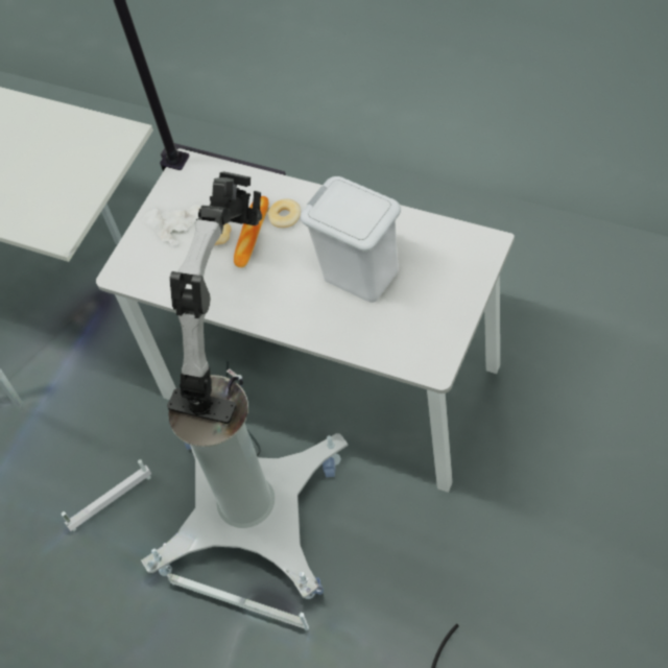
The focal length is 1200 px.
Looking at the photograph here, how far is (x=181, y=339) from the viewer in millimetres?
4592

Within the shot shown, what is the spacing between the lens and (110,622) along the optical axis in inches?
157.60

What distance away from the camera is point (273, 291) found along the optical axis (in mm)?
3731

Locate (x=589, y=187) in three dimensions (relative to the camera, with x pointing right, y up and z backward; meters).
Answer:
(1.009, 0.580, -4.762)

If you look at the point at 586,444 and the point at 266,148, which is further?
the point at 266,148

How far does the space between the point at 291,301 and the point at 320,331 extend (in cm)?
15.0

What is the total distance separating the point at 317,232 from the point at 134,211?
1714 millimetres

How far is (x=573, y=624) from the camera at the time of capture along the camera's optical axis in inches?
150.21

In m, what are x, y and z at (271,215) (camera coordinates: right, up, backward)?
(-0.199, 0.380, -3.863)

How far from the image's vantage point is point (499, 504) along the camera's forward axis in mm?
4068

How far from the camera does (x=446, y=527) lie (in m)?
4.046

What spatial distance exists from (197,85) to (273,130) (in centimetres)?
46.8

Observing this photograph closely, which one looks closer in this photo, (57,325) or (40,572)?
(40,572)

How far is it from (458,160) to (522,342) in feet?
3.016

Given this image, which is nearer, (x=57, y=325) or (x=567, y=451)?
(x=567, y=451)

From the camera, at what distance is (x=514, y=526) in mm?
4019

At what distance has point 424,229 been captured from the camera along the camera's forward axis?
3.795 m
